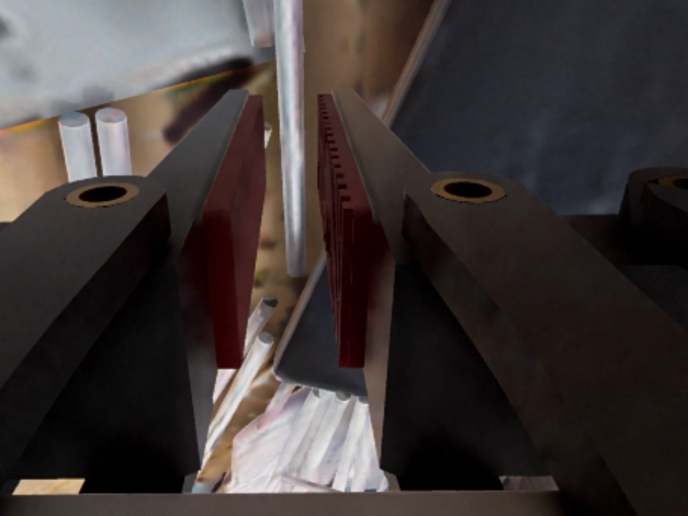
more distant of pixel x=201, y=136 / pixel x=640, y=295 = pixel x=201, y=136
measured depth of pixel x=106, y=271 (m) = 0.034
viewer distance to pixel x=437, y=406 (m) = 0.051
